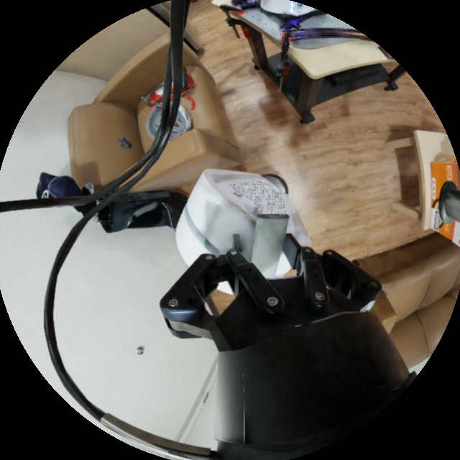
For alignment with the point at (218, 198), would you move the gripper left or right?

Left.

For alignment with the point at (241, 203), would you move the gripper left or right?

Left.

For alignment with the point at (201, 248), would you move the gripper left or right?

Left.

How far is the point at (218, 198) in front of your fingers, counting only the gripper's forward direction?

18 mm.

in gripper frame, up/down to the point at (201, 248)?

Down by 17 mm.

Advance the TCP 100 mm along its approach direction: would it remain short of the point at (241, 203)? Return a boolean.

False

